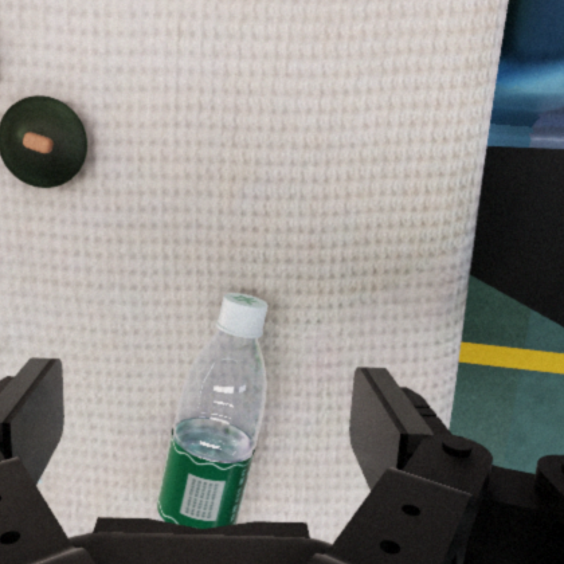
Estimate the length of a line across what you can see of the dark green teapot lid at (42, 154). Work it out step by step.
True size: about 6.1 cm
Opposite edges: (42, 95), (42, 187)
Size in pixels = 187 - 95 = 92 px
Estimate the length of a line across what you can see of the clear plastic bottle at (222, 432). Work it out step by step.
True size: about 6.0 cm
Opposite edges: (174, 421), (257, 440)
Size in pixels = sqrt((257 - 174)^2 + (440 - 421)^2) = 85 px
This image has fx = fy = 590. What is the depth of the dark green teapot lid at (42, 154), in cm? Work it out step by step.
Distance = focal length * true size / size in pixels = 590 * 6.1 / 92 = 39.1 cm
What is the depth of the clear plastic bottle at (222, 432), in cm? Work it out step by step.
Distance = focal length * true size / size in pixels = 590 * 6.0 / 85 = 41.6 cm
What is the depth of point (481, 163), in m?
0.416
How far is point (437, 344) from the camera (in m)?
0.447
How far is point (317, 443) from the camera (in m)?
0.467
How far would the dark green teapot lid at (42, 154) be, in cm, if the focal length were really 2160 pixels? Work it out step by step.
Distance = focal length * true size / size in pixels = 2160 * 6.1 / 92 = 143.2 cm
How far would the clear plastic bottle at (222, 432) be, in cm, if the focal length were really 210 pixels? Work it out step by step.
Distance = focal length * true size / size in pixels = 210 * 6.0 / 85 = 14.8 cm
